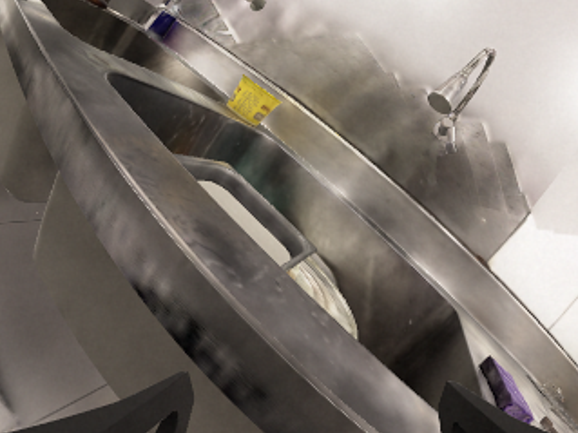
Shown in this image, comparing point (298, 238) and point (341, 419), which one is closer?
point (341, 419)

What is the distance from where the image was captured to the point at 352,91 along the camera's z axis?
33.48 inches

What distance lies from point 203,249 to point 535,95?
35.63 inches

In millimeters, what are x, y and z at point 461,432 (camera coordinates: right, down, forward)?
(53, 68, 79)

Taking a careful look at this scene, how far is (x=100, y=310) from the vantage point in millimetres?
344

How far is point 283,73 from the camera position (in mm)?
923

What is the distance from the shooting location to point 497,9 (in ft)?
2.235

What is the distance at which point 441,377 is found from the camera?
44.4cm

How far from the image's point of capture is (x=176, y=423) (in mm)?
91

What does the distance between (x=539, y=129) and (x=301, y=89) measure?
66.5 centimetres

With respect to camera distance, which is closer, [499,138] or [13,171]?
[13,171]

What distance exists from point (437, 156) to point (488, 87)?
0.243 meters

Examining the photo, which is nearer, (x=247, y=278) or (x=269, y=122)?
(x=247, y=278)

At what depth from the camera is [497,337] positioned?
0.708m

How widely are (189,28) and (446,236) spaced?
108.7 cm

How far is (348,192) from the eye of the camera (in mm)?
849

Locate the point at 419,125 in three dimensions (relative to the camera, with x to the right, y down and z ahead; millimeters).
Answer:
(332, -238, 789)
